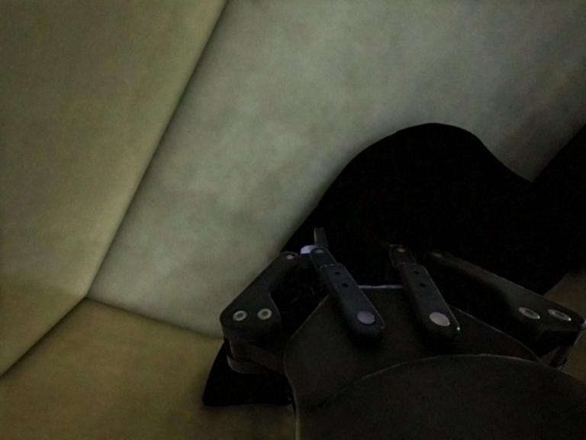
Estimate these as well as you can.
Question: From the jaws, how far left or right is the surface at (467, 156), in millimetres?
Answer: Around 89 millimetres to the right.

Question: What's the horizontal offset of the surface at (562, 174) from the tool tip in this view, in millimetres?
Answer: 239 millimetres to the right.

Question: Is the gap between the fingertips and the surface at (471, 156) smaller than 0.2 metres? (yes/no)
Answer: yes

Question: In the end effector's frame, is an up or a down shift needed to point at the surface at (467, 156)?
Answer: Move up.

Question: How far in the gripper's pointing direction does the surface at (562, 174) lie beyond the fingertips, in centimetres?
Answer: Estimated 7.3 centimetres.

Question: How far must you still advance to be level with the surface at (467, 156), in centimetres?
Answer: Looks like 1.0 centimetres.

